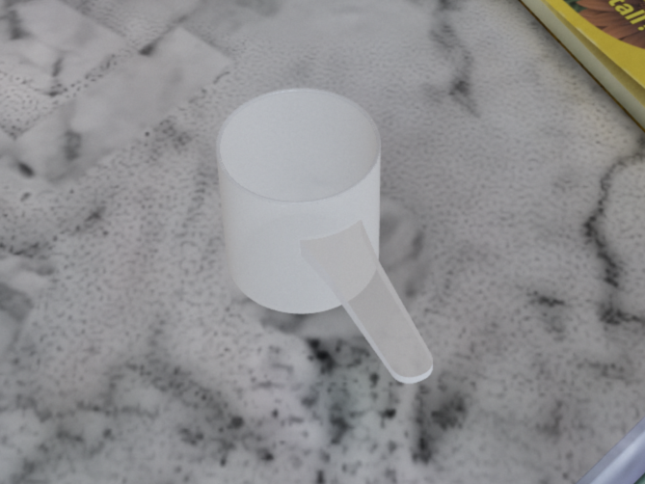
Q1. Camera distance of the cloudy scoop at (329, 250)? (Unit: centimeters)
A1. 59.8

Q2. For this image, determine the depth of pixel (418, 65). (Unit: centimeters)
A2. 69.9

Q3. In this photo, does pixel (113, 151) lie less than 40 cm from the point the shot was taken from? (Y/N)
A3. N

